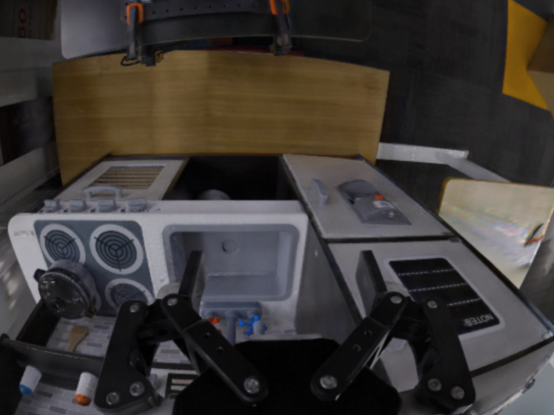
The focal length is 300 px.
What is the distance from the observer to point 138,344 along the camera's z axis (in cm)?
12.3

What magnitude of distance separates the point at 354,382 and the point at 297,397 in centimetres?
2.2

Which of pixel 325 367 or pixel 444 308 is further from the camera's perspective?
pixel 444 308

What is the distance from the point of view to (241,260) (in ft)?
2.14

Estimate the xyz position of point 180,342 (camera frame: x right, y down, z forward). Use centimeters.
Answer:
(-4.6, 6.5, 13.0)

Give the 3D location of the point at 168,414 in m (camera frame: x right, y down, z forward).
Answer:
(-0.038, 0.073, 0.084)

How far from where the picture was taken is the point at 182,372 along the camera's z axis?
1.288 feet

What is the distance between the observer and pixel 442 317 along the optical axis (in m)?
0.12

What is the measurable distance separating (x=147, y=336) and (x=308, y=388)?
80 millimetres

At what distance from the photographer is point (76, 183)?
0.68 meters

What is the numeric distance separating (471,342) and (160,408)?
1.140ft

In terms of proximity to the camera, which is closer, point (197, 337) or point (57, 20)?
point (197, 337)

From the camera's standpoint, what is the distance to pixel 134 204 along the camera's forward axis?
54.9cm

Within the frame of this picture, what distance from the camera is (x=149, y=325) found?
0.392ft

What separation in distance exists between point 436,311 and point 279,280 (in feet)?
1.80

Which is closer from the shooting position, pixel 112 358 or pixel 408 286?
pixel 112 358

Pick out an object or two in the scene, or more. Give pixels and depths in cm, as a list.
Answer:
- fridge door [351, 194]: 69.9 cm
- black pot lid [65, 289]: 46.8 cm

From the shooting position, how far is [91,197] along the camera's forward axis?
0.60m
